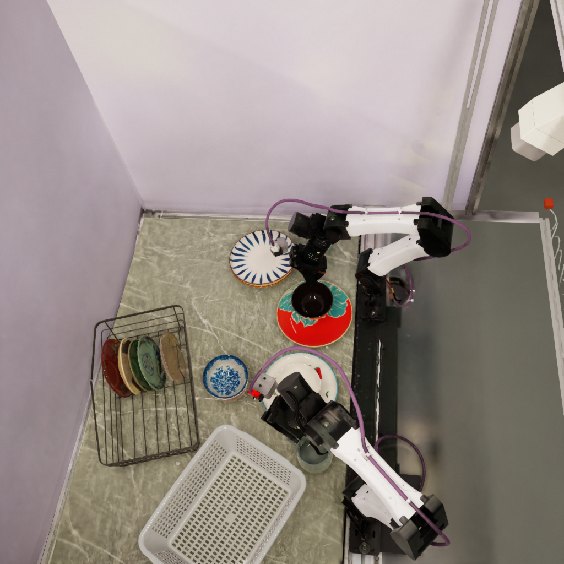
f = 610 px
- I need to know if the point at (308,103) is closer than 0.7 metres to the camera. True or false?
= false
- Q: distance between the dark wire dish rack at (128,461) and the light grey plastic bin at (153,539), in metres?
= 0.19
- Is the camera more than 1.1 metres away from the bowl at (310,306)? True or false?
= true
